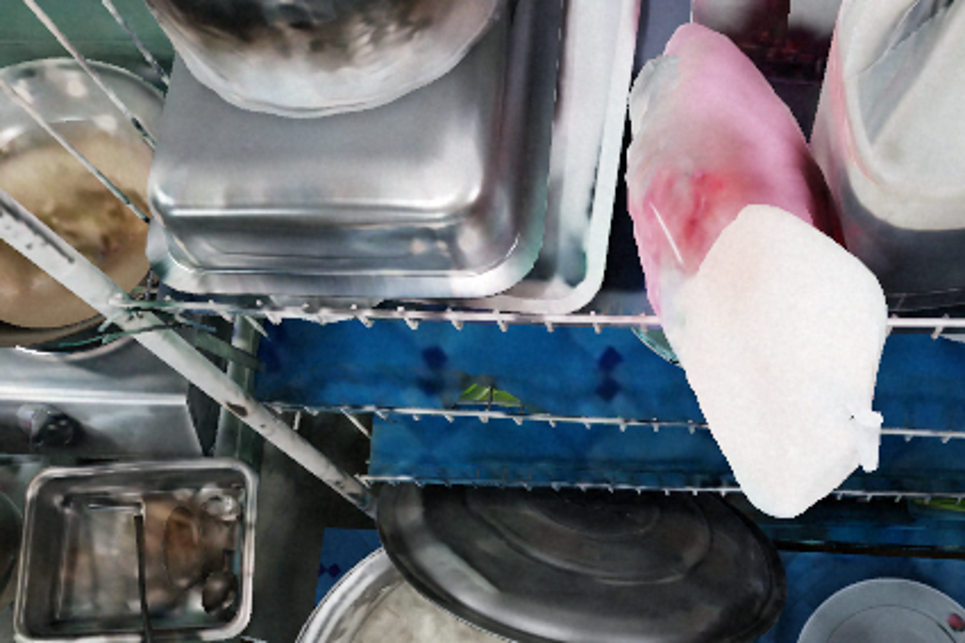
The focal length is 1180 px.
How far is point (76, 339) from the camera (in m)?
1.227
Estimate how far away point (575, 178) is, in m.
0.790
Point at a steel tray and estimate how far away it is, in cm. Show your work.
Location: (57, 530)
Opposite edges: (18, 553), (253, 553)
Span in pixels = 253 - 18 = 235 px
Actual span: about 25.1 cm
Distance = focal length * actual span / span in pixels = 1180 * 25.1 / 235 = 126.0 cm
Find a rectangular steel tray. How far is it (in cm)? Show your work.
Location: (430, 198)
Opposite edges: (161, 117), (553, 125)
Span in pixels = sqrt((553 - 161)^2 + (125 - 117)^2) = 392 px
Actual span: about 24.1 cm
Distance = focal length * actual span / span in pixels = 1180 * 24.1 / 392 = 72.5 cm
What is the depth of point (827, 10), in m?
0.712
